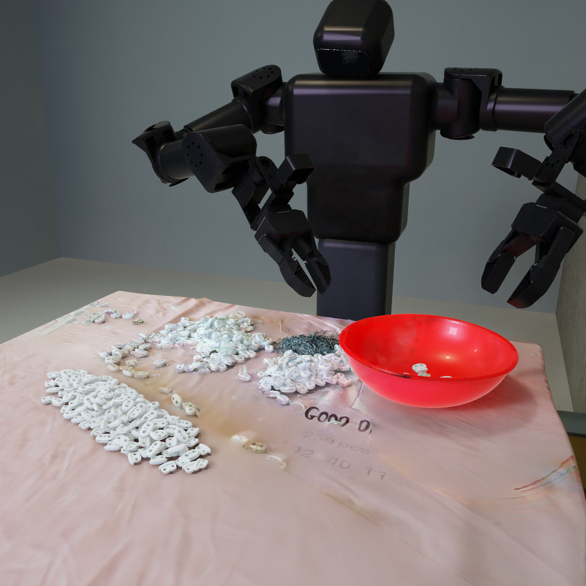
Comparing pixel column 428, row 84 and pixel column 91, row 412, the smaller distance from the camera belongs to pixel column 91, row 412.
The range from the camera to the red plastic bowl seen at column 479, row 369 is 35 inches.
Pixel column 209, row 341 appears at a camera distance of 39 inches.
